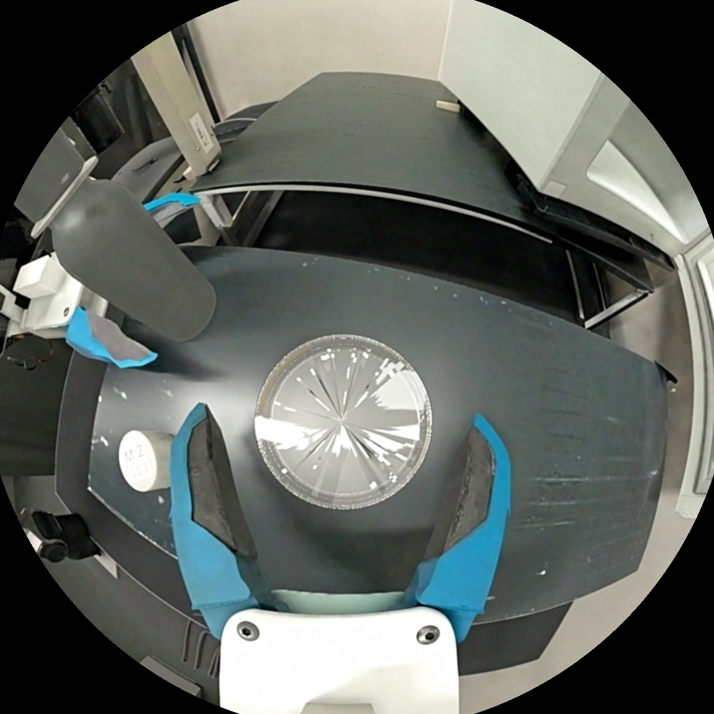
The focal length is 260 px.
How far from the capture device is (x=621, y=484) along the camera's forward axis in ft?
0.407

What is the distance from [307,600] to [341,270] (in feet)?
0.616

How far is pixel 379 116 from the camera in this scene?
242 mm

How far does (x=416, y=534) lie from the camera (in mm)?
127

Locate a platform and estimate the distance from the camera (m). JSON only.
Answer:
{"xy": [442, 162], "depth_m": 0.208}

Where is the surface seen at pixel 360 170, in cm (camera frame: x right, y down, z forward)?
(0.3, -17.6, 20.2)

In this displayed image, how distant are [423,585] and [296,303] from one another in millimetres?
166

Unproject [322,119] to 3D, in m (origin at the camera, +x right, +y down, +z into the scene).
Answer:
(-0.046, -0.316, 0.240)

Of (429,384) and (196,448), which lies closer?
(196,448)

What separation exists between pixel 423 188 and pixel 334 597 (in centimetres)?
28.5

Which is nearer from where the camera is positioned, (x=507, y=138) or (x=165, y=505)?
(x=165, y=505)

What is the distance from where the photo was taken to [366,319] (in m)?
0.163

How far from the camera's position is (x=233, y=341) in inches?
6.29

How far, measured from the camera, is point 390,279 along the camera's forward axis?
0.562 ft

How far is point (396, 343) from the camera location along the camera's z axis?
15.9 centimetres

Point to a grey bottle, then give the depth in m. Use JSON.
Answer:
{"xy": [94, 229], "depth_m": 0.057}

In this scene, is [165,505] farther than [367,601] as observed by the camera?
Yes

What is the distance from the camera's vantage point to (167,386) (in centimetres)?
15.1

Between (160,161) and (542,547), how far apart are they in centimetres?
55.5

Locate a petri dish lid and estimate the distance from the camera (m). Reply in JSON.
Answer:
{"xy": [333, 391], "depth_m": 0.131}
